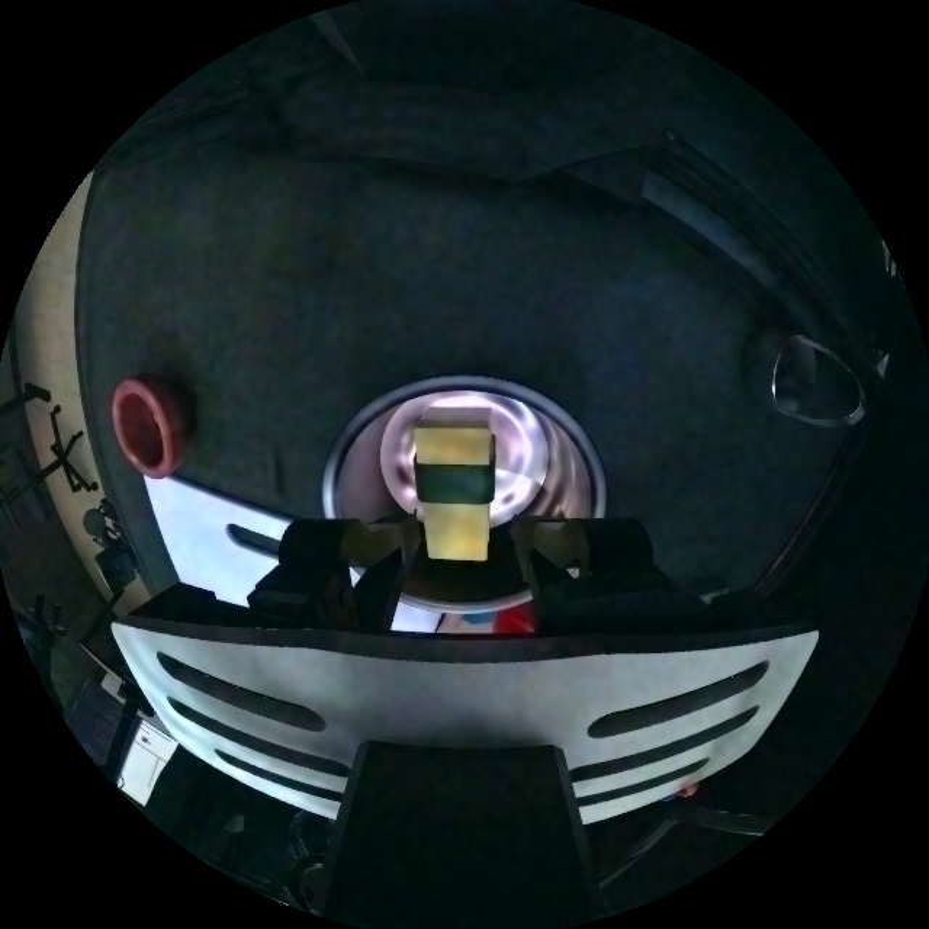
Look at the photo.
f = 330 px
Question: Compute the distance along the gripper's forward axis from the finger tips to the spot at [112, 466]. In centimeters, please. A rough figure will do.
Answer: Approx. 3 centimeters.

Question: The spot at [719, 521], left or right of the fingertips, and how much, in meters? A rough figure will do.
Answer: Right 0.20 meters.

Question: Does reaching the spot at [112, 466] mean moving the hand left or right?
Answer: Left.

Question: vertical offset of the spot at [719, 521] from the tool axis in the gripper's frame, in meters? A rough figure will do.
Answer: Down 0.02 meters.

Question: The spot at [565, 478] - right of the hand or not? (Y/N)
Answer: Y.

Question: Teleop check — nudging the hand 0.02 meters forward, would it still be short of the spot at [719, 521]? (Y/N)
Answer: Y.

